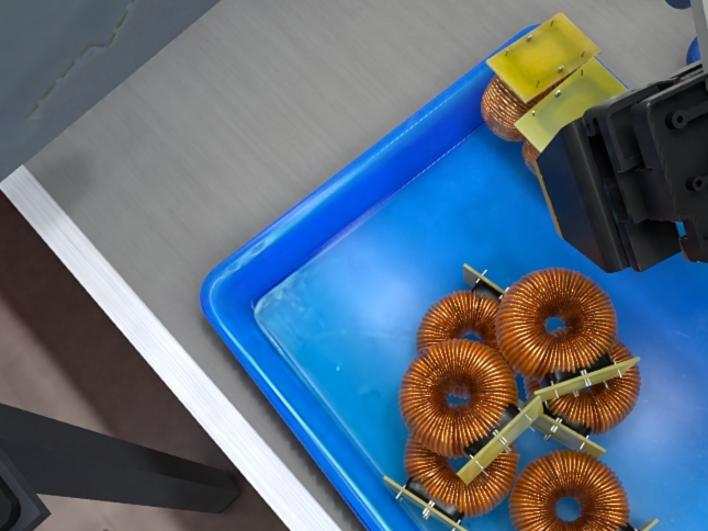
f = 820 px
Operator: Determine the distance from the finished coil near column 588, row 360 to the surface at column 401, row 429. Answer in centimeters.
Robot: 10.6
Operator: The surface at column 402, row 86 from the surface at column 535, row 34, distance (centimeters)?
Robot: 9.2
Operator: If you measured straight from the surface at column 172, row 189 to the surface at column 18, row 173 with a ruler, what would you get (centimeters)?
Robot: 9.7
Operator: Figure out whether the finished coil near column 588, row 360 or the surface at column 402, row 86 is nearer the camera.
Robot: finished coil near column 588, row 360
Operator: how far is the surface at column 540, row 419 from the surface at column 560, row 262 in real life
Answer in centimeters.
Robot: 9.2
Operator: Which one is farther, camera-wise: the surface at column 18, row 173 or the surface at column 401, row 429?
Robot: surface at column 18, row 173
